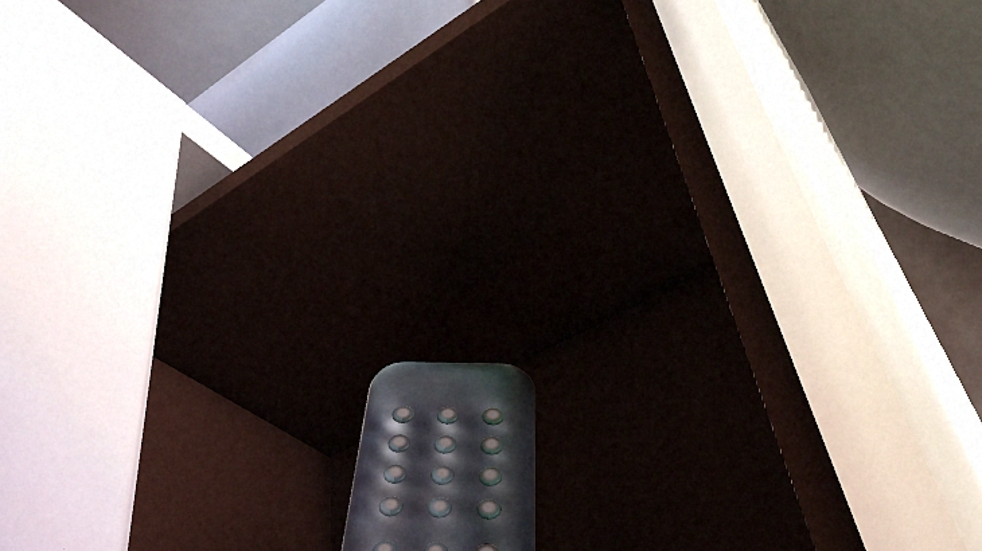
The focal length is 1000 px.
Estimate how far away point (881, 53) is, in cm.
31.1
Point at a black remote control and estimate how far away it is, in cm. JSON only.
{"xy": [470, 430], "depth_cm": 26.1}
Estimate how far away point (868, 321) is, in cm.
16.5
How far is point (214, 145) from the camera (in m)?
0.37
